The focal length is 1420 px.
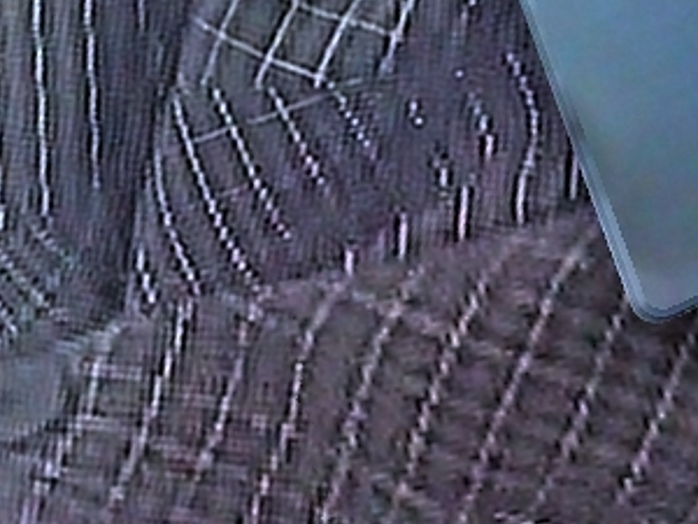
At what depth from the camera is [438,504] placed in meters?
0.31

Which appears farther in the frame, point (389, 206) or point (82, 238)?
point (82, 238)

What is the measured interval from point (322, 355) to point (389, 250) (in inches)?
1.06

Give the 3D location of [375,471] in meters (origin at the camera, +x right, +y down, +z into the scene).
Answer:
(0.006, 0.045, 0.308)

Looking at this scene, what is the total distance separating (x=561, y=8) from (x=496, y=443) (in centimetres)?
9.1

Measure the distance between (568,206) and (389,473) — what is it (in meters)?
0.07

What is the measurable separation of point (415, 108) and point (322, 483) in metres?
0.08

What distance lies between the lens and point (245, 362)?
31.7cm

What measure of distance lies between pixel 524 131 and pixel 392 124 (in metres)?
0.03

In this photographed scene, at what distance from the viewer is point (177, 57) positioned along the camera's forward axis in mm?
321

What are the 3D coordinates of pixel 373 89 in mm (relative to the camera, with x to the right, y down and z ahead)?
(5, -37, 310)

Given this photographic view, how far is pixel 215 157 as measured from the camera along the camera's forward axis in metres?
0.32

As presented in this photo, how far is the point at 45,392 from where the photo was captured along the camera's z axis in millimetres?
347

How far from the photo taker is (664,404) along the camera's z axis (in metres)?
0.30

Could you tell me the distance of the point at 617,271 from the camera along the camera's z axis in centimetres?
29.4

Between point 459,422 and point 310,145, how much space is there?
0.07m

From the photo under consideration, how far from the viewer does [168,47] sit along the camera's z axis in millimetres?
323

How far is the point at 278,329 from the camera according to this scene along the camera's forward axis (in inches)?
12.30

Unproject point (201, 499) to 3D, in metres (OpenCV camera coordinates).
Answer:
(-0.034, 0.054, 0.324)

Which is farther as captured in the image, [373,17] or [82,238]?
[82,238]
